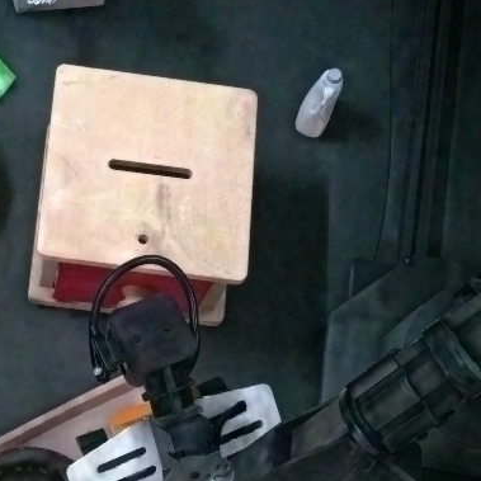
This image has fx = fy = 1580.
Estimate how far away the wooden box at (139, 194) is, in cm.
112.0
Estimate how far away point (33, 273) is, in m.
1.201
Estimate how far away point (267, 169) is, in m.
1.264
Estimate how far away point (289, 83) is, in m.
1.294
